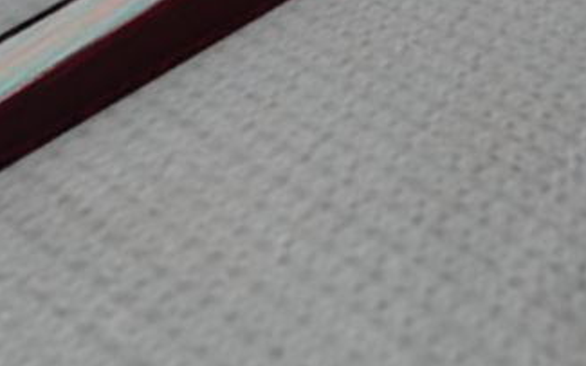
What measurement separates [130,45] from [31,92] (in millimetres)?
35

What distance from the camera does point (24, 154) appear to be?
0.234 metres

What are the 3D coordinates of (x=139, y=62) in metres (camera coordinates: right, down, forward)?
(-0.050, -0.039, 0.251)

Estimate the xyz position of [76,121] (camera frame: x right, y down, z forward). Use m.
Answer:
(-0.067, -0.019, 0.242)

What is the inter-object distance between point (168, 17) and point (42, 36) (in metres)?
0.040

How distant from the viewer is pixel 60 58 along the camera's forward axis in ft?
0.768

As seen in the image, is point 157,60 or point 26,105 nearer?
point 26,105

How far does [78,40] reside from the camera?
0.783 ft

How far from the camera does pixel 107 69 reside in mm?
244

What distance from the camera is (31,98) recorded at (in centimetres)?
23.0

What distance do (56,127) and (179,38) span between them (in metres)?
0.050

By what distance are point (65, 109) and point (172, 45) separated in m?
0.042

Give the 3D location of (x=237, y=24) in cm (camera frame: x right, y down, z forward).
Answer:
(-2.0, -5.6, 27.2)

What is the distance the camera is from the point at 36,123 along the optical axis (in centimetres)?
23.4

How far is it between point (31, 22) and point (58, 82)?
0.026m

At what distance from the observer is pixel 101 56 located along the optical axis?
241 millimetres

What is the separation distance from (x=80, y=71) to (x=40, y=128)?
21mm

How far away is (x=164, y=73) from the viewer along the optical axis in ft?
0.848

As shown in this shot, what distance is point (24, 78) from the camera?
0.753ft
